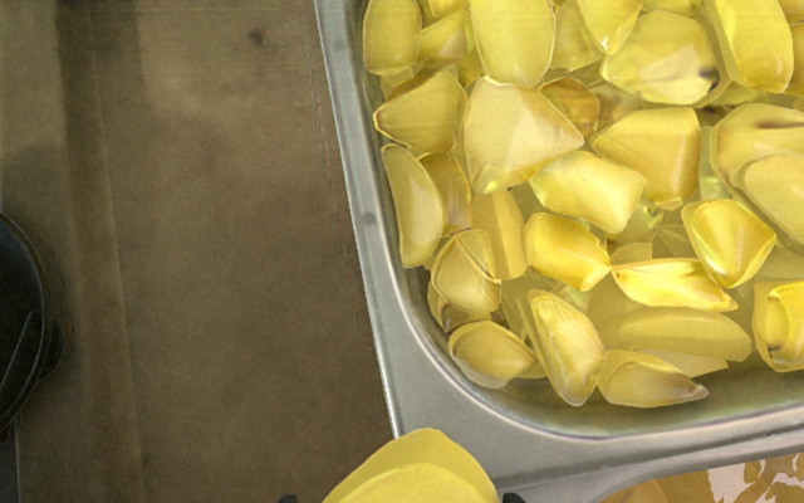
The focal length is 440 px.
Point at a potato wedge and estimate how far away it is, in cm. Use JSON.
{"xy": [607, 206], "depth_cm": 17.5}
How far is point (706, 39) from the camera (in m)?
0.195
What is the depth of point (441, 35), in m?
0.197
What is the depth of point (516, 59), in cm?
17.9
